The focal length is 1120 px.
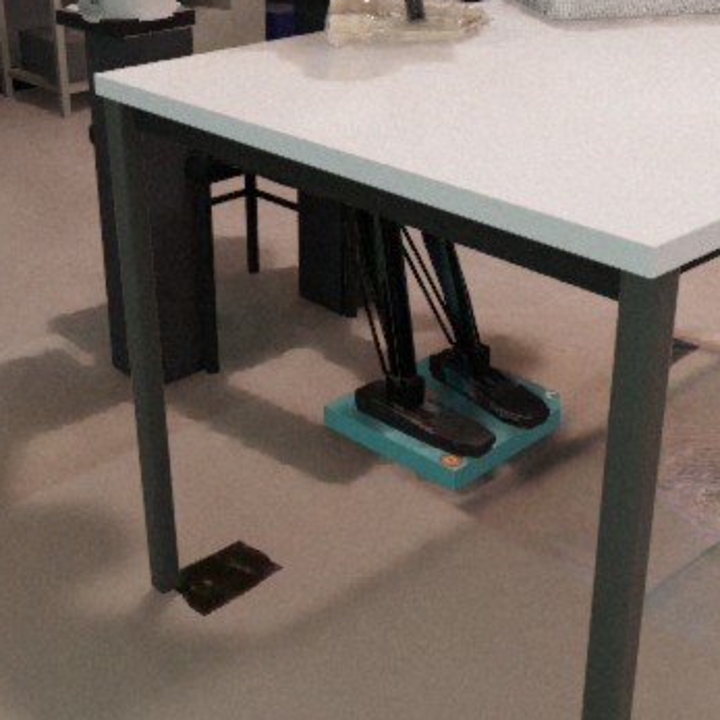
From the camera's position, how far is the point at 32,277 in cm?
264.3

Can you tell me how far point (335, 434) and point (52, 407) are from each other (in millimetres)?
539

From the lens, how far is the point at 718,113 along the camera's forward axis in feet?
3.629

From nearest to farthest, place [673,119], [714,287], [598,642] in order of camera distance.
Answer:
1. [598,642]
2. [673,119]
3. [714,287]

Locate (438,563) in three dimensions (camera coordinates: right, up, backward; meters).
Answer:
(0.112, -0.294, -1.710)

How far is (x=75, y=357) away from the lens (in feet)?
7.455

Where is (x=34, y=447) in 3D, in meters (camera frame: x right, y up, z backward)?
(-0.578, -0.154, -1.970)

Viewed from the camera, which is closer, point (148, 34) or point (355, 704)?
point (355, 704)

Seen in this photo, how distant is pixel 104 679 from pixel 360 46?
881 mm

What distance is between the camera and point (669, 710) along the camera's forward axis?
57.84 inches

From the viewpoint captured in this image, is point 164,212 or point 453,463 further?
point 164,212

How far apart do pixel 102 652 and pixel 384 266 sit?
2.526 feet

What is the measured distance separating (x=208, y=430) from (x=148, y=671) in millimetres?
599

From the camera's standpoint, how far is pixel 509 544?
175.4cm

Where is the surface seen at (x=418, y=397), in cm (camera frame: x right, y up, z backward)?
(9.7, -6.0, -195.0)

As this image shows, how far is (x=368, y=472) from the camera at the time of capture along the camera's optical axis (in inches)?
75.60

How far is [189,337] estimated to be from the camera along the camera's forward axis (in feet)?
7.127

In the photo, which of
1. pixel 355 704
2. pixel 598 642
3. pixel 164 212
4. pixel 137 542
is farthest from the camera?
pixel 164 212

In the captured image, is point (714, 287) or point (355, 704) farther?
point (714, 287)

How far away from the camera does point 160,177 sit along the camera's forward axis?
6.526 feet

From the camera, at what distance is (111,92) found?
1265mm

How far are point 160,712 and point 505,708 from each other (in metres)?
0.426

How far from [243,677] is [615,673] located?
0.635m
